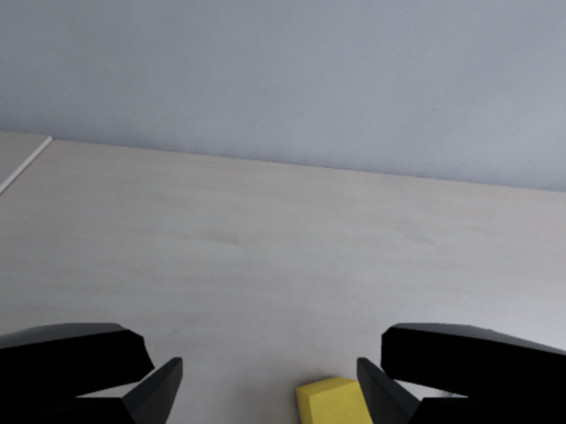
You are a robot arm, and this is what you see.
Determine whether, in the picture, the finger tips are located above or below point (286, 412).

In the picture, the finger tips are above point (286, 412).

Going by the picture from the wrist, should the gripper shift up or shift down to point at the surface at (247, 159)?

For the jaws to point directly at the surface at (247, 159), the camera frame direction is up.

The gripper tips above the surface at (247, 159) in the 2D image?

No.

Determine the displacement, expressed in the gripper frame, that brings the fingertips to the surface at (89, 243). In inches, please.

From the current fingertip position, the surface at (89, 243) is reached by moving 11.5 in to the left, 0.3 in up and 9.1 in forward.

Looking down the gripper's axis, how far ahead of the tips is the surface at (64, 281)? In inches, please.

For the fingertips to be even with the surface at (64, 281), the arm must advance 7.7 in.

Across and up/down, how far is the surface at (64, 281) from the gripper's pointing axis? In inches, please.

In gripper coordinates, pointing the fingers straight at the surface at (64, 281) calls for a shift of 11.8 in to the left and 1.5 in down.

